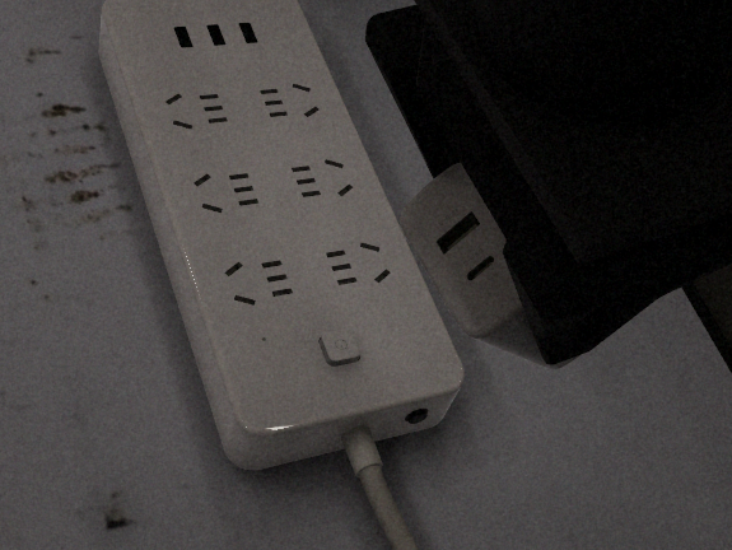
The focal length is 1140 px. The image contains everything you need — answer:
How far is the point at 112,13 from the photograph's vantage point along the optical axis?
476 millimetres

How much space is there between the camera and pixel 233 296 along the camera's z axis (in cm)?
40.8

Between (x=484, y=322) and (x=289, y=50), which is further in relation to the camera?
(x=289, y=50)

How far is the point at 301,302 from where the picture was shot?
413mm

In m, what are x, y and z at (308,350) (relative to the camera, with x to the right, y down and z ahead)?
(-0.020, 0.026, 0.402)

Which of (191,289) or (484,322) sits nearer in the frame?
(484,322)

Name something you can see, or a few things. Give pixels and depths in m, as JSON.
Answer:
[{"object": "white power strip", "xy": [325, 284], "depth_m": 0.420}]

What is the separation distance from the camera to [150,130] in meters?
0.444

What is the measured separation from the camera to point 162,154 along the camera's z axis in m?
0.438

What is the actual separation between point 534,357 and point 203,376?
0.474ft

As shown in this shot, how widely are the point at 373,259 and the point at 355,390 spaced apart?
5.8cm

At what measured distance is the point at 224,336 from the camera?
15.65 inches

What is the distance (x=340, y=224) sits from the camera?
1.438 ft

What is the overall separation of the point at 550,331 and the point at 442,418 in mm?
162

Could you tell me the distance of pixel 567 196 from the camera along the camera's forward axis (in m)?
0.218

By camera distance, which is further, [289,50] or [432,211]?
[289,50]

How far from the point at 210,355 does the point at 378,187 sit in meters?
0.102

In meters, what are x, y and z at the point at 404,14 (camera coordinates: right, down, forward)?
(0.010, -0.066, 0.286)
